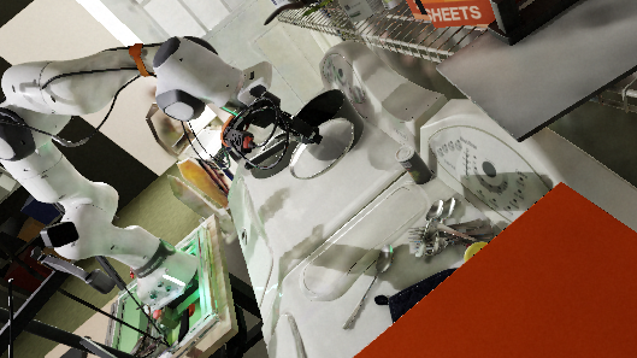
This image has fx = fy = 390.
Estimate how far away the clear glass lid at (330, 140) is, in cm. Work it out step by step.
True span ≈ 19.1 cm
Endpoints: (290, 173), (352, 123)
Span in pixels = √((352 − 290)² + (173 − 123)²) = 80 px
Depth = focal length × true span / span in pixels = 390 × 19.1 / 80 = 93.1 cm
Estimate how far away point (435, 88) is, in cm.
155.5
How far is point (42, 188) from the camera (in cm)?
95.5
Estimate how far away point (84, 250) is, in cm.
101.0
